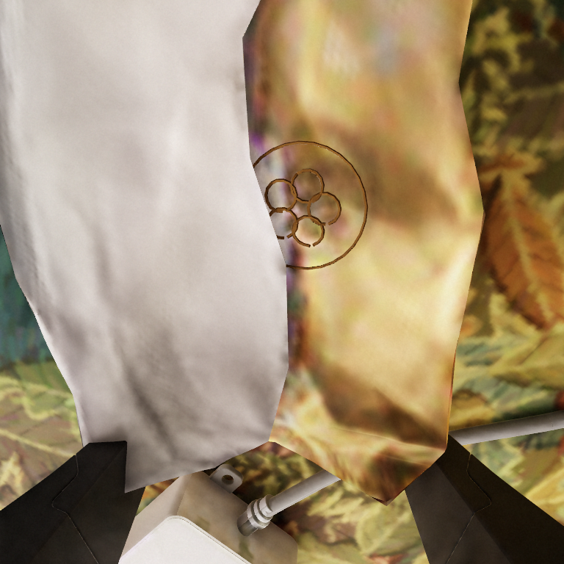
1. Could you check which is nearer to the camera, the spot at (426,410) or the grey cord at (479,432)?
the spot at (426,410)
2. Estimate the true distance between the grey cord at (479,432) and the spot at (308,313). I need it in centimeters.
12.4 centimetres
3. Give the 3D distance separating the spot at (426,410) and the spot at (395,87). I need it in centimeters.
7.3 centimetres
